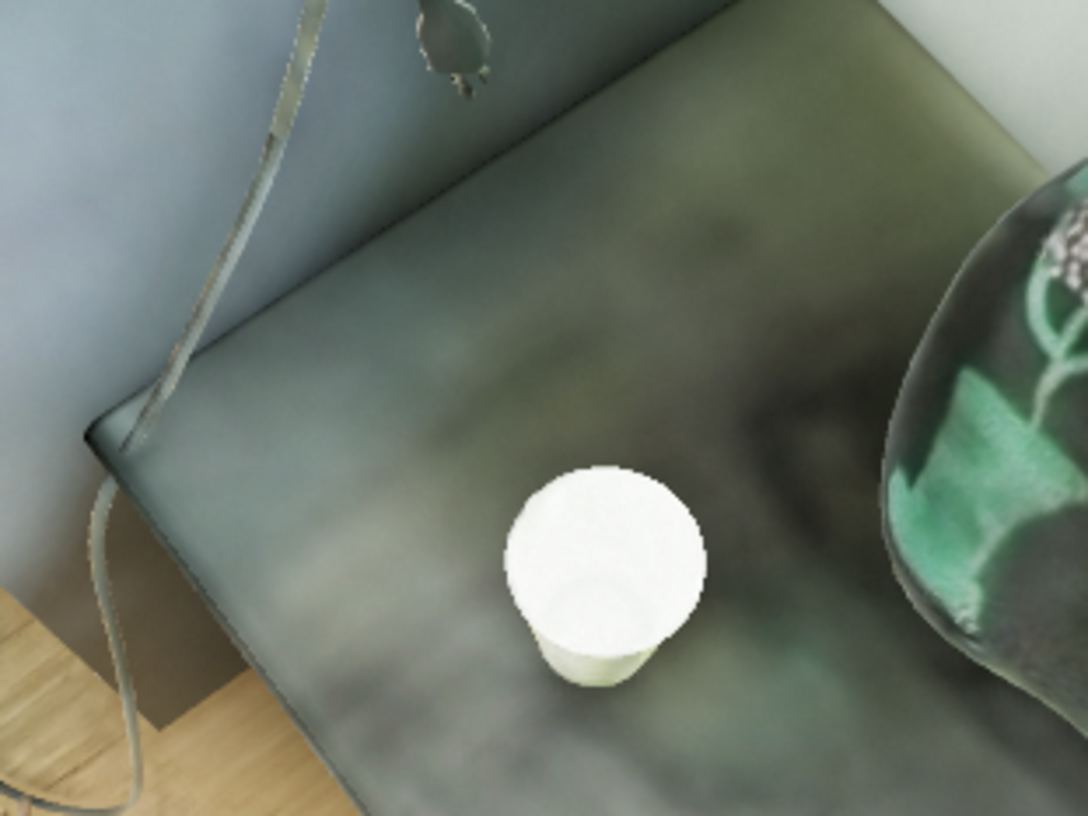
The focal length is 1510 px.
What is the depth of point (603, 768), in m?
0.762
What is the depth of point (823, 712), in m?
0.770
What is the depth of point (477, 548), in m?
0.799
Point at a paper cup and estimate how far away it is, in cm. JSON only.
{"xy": [592, 621], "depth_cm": 77.9}
